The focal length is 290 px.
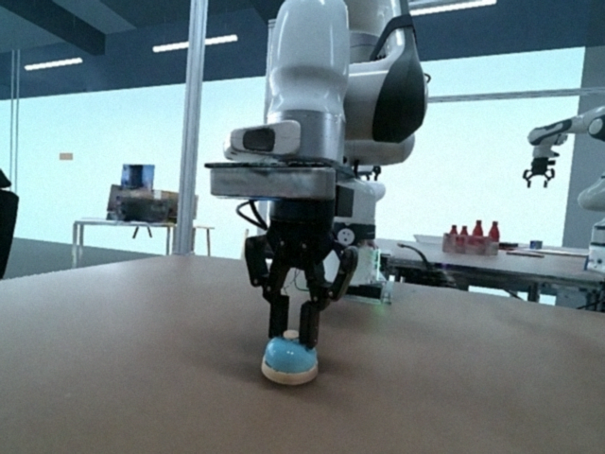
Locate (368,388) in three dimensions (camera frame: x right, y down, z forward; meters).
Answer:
(0.071, 0.175, 0.310)

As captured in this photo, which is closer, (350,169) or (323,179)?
(323,179)

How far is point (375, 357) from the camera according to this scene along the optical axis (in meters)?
0.38

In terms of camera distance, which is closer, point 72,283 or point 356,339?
point 356,339

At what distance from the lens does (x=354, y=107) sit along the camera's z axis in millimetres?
348

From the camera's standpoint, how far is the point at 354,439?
0.780 feet

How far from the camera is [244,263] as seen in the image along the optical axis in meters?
0.96

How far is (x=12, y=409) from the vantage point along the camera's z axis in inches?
9.60

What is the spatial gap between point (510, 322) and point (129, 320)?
689mm

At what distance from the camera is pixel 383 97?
1.090 ft

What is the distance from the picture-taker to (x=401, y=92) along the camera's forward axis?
12.74 inches

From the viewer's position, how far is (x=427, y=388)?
1.044 feet

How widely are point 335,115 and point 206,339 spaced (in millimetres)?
333

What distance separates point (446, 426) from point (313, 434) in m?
0.12

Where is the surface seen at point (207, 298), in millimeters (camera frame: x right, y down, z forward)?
(-189, 142, 571)

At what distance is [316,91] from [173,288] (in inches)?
20.63
